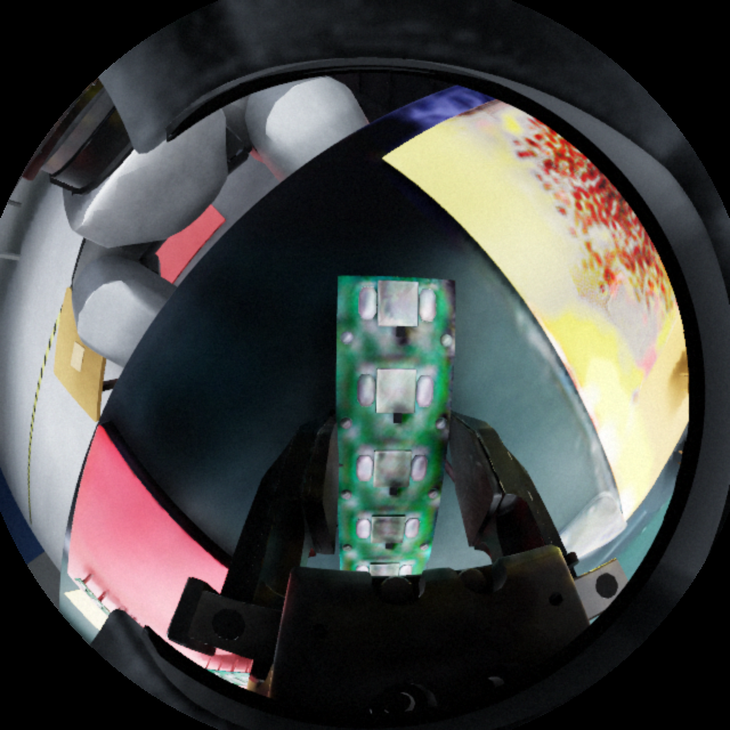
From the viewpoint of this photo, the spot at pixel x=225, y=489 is 13 centimetres away.
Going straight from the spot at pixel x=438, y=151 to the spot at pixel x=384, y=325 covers 10 centimetres.
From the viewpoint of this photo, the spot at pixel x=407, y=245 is 11 centimetres away.
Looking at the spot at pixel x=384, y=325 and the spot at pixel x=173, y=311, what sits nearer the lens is the spot at pixel x=384, y=325.
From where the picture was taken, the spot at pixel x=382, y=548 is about 10 centimetres away.
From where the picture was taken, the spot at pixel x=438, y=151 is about 10 centimetres away.
